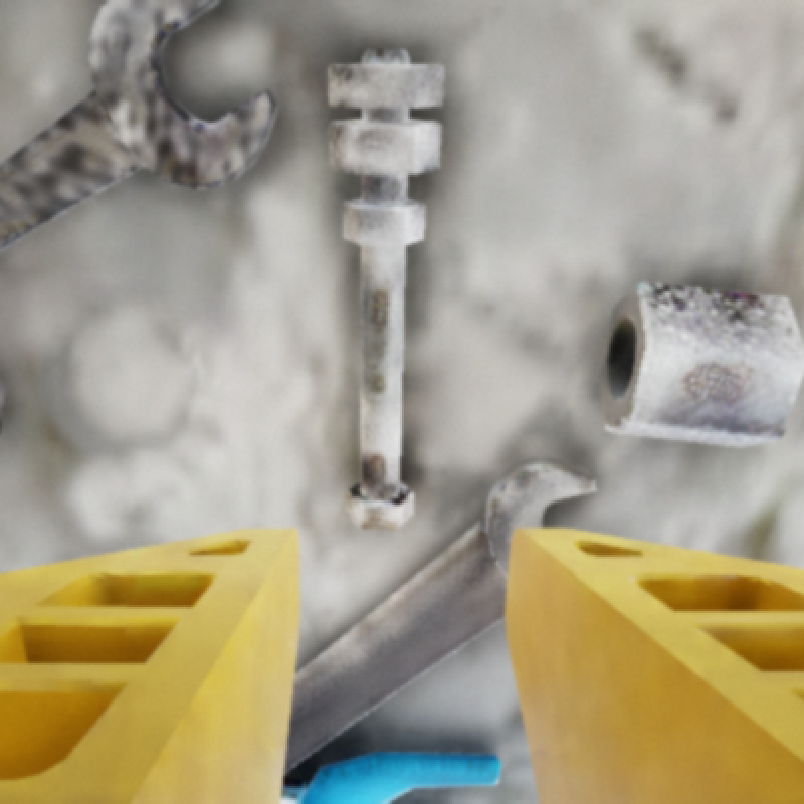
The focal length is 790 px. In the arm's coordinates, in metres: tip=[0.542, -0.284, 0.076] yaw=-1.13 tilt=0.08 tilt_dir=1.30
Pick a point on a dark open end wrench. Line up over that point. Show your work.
Dark open end wrench: pixel (137, 37)
Where the gripper would land: (401, 426)
Error right in the image ≈ -0.036 m
Error up in the image ≈ 0.057 m
Image right, in the arm's axes = (cos(yaw), sin(yaw)) = (cos(-1.13), sin(-1.13)) = (0.427, -0.904)
Image up, in the arm's axes = (-sin(yaw), cos(yaw)) = (0.904, 0.427)
Move = error right × image right + error up × image up = -0.036 × (0.427, -0.904) + 0.057 × (0.904, 0.427) = (0.036, 0.057) m
New position = tip + move = (0.542, -0.284) + (0.036, 0.057) = (0.578, -0.227) m
Distance to move = √(0.036² + 0.057²) = 0.067 m
Lined up before the move (within 0.02 m)? 0.067 ≥ 0.02, so no
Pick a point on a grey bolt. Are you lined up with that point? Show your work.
Grey bolt: pixel (396, 224)
Where the gripper would land: (401, 426)
Error right in the image ≈ -0.001 m
Error up in the image ≈ 0.034 m
Image right, in the arm's axes = (cos(yaw), sin(yaw)) = (cos(-1.13), sin(-1.13)) = (0.427, -0.904)
Image up, in the arm's axes = (-sin(yaw), cos(yaw)) = (0.904, 0.427)
Move = error right × image right + error up × image up = -0.001 × (0.427, -0.904) + 0.034 × (0.904, 0.427) = (0.030, 0.015) m
New position = tip + move = (0.542, -0.284) + (0.030, 0.015) = (0.572, -0.269) m
Distance to move = √(0.030² + 0.015²) = 0.034 m
Lined up (within 0.02 m)? 0.034 ≥ 0.02, so no
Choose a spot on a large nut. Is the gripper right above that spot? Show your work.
Large nut: pixel (686, 346)
Where the gripper would land: (401, 426)
Error right in the image ≈ 0.036 m
Error up in the image ≈ 0.020 m
Image right, in the arm's axes = (cos(yaw), sin(yaw)) = (cos(-1.13), sin(-1.13)) = (0.427, -0.904)
Image up, in the arm's axes = (-sin(yaw), cos(yaw)) = (0.904, 0.427)
Move = error right × image right + error up × image up = 0.036 × (0.427, -0.904) + 0.020 × (0.904, 0.427) = (0.033, -0.024) m
New position = tip + move = (0.542, -0.284) + (0.033, -0.024) = (0.575, -0.308) m
Distance to move = √(0.033² + (-0.024)²) = 0.041 m
Lined up (within 0.02 m)? 0.041 ≥ 0.02, so no
